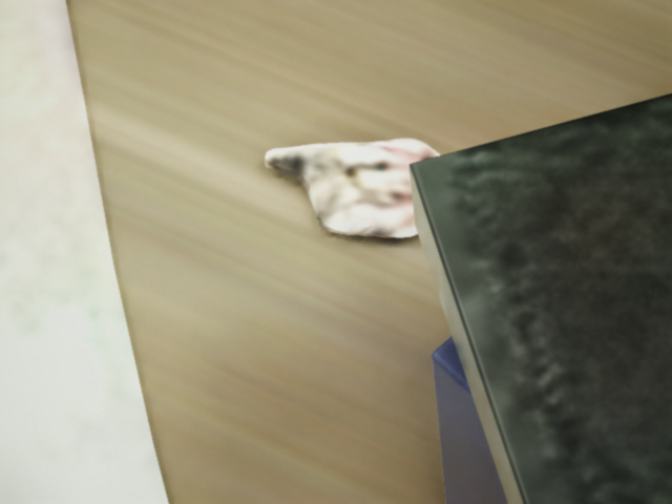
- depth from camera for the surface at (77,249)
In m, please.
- 0.500 m.
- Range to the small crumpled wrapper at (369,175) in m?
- 0.497 m.
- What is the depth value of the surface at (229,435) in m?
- 0.476 m.
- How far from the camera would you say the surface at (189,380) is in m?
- 0.483 m.
